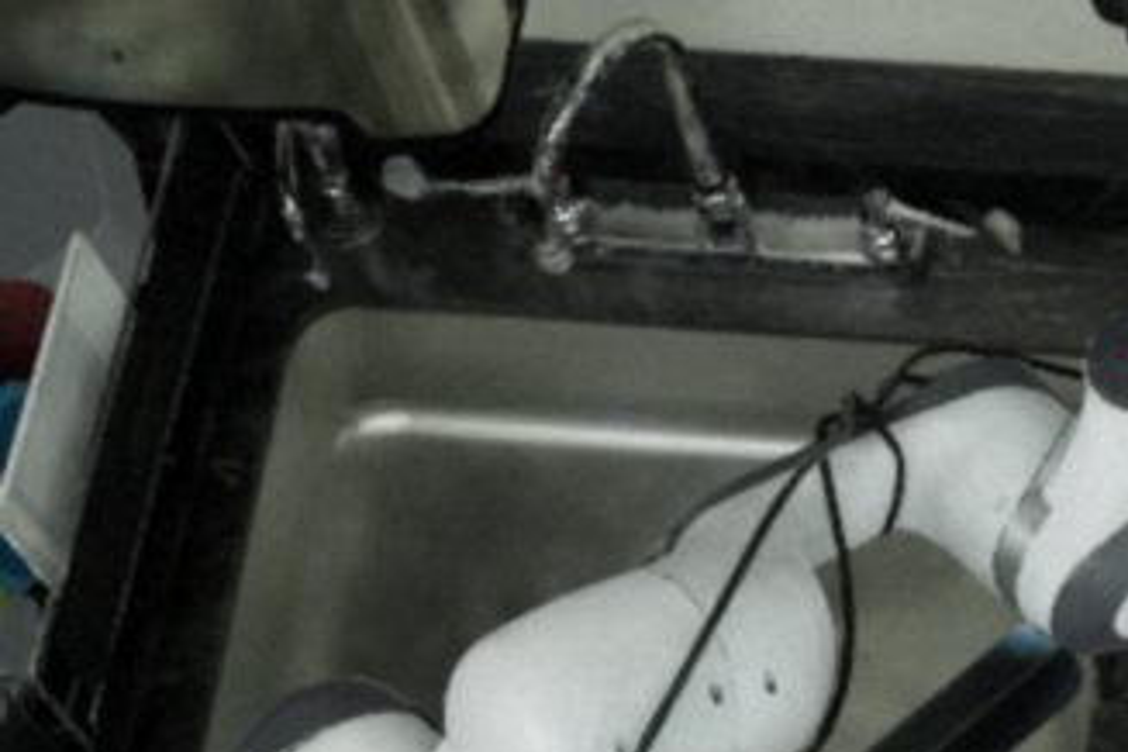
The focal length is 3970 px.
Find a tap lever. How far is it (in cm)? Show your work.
Position in the image: (394, 174)
Endpoints: (383, 173), (499, 193)
Span in pixels = √((499 - 383)² + (193 - 173)²) = 118 px
True span ≈ 7.3 cm
Distance from the camera = focal length · true span / span in pixels = 3970 · 7.3 / 118 = 245.6 cm
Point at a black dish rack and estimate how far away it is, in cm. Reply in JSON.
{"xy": [194, 212], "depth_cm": 236.6}
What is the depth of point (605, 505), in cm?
256.2
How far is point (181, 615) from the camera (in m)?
2.390
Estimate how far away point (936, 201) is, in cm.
246.7
